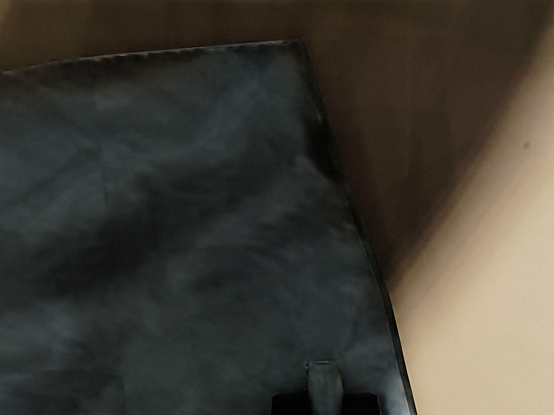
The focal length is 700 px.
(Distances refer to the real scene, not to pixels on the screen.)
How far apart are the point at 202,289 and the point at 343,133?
63mm

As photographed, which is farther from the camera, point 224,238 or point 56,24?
point 56,24

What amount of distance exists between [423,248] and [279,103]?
2.83 inches

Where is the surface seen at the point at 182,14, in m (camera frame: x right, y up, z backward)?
(-0.027, 0.056, -0.203)

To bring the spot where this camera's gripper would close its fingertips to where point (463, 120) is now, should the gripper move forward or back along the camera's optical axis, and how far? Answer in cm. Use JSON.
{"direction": "forward", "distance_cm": 2.6}

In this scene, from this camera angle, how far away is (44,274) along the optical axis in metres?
0.18

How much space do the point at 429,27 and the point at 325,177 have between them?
6.0 cm

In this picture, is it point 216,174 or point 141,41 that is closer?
point 216,174

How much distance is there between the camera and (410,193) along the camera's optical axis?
0.21 meters

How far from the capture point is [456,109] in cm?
20.4

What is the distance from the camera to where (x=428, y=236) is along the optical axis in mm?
211

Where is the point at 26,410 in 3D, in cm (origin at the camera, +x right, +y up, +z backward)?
(-6.9, -5.6, -19.5)

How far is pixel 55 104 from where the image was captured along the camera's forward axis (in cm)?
16.3

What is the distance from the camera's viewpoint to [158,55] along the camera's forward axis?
0.528 ft

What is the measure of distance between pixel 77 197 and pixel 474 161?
0.11m

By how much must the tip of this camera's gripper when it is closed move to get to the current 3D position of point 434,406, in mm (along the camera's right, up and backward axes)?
(38, -14, -42)

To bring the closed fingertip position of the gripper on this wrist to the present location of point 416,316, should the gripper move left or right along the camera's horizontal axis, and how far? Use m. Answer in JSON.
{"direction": "right", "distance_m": 0.031}

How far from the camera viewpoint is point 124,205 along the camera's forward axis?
0.581ft

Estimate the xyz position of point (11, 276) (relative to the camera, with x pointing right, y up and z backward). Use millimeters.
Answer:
(-67, -18, -180)

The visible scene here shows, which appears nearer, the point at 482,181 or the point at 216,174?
the point at 216,174

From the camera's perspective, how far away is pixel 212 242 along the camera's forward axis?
178 millimetres

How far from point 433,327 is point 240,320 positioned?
0.07 m

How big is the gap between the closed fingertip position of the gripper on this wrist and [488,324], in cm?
6.6

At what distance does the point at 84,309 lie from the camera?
184 millimetres

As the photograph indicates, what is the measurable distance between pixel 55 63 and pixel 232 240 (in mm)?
59
